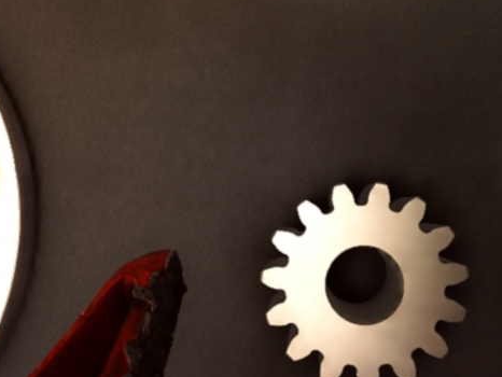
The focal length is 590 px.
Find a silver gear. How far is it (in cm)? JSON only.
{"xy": [373, 326], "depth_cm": 11.7}
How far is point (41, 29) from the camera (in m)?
0.15
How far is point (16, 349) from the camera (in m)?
0.15
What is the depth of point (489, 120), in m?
0.14
